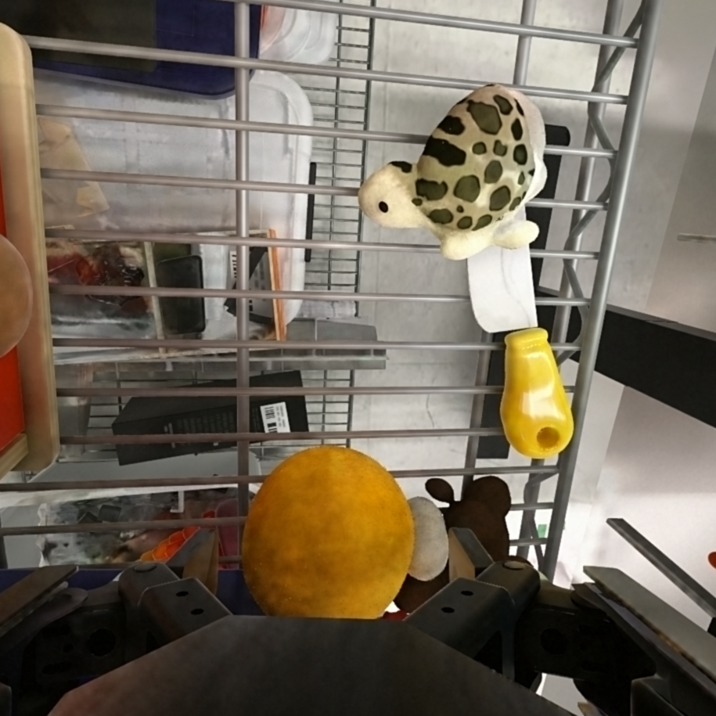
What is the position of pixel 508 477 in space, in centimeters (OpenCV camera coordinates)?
(33.5, 26.7, 112.2)

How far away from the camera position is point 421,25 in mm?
831

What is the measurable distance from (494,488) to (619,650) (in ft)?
0.35

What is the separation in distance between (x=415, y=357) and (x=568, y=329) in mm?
346

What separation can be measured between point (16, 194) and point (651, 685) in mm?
204

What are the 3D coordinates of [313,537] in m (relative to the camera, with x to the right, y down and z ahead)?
(-0.014, 0.057, 0.158)

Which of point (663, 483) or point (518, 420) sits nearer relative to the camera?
point (518, 420)

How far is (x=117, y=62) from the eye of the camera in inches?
17.92

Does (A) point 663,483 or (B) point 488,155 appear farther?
(A) point 663,483

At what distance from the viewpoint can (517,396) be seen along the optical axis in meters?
0.20

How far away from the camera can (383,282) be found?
3.109 feet

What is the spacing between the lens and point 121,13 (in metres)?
0.45

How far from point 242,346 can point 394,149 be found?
78.8 centimetres

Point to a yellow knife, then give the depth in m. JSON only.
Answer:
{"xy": [522, 411], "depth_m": 0.205}

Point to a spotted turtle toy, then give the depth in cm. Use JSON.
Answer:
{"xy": [491, 167], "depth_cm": 15.9}

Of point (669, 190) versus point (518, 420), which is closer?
point (518, 420)

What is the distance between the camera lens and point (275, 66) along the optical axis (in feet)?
0.55

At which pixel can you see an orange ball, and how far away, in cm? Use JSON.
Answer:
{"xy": [297, 531], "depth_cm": 16.0}

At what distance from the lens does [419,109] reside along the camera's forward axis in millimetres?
869

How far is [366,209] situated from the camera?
17.3cm
